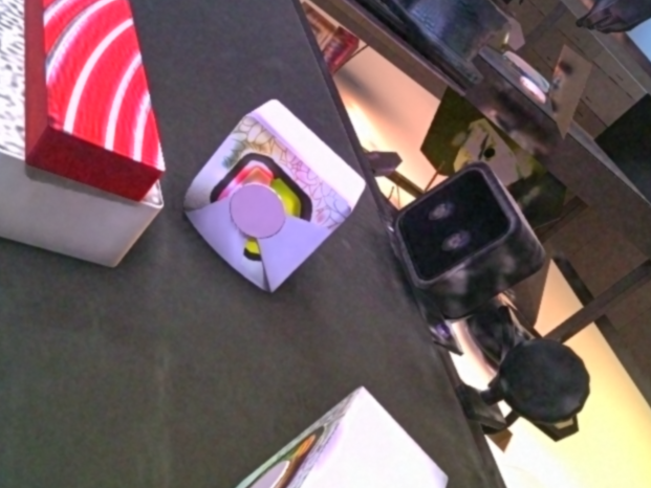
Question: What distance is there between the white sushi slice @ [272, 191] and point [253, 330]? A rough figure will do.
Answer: roughly 4 cm

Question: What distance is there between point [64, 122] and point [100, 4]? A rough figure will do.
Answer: roughly 6 cm

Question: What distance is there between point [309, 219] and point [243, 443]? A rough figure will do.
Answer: roughly 6 cm

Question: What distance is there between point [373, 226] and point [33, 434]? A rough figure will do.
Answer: roughly 19 cm

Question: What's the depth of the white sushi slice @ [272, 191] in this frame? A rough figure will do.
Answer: I'd say 17 cm.

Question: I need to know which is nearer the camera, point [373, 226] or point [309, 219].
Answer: Going with point [309, 219].

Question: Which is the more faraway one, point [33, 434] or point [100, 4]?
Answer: It would be point [100, 4].

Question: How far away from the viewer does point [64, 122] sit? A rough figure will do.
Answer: 12 cm, roughly.

